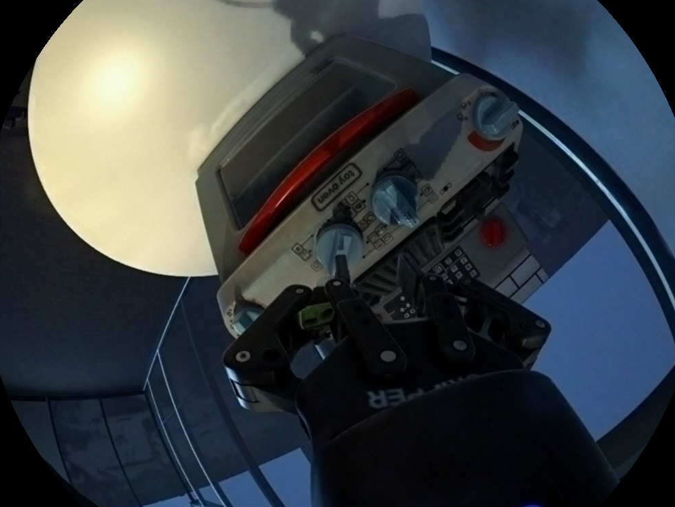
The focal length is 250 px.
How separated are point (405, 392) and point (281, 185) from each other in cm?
21.2

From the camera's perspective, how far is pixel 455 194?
8.19 inches

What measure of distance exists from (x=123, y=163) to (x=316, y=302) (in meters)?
0.452

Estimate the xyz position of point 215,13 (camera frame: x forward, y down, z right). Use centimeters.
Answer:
(20.9, -34.9, -17.9)

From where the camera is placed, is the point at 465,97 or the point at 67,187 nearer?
the point at 465,97

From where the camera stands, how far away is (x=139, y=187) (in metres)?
0.359

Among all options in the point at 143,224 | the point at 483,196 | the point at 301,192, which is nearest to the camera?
the point at 301,192

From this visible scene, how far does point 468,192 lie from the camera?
0.235 m

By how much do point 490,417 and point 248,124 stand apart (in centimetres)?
42.1

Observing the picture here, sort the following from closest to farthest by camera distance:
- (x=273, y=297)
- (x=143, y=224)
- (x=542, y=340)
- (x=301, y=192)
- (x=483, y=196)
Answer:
1. (x=542, y=340)
2. (x=273, y=297)
3. (x=301, y=192)
4. (x=483, y=196)
5. (x=143, y=224)

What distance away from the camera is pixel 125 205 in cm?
36.2

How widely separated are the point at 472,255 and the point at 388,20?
47.9 centimetres

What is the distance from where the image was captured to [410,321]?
3.87 inches

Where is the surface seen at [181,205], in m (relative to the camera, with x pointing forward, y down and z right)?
(0.452, -0.102, -0.334)

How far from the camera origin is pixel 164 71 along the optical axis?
0.789 ft

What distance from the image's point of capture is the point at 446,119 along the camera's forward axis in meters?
0.170

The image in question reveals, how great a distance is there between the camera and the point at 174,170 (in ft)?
1.263

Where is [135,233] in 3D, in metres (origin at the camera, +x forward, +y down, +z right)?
(0.422, -0.044, -0.446)

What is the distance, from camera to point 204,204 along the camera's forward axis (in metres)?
0.342

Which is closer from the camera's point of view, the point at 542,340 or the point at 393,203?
the point at 542,340

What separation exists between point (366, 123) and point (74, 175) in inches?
19.33

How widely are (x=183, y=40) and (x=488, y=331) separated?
0.477 metres

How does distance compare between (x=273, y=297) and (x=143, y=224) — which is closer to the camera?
(x=273, y=297)
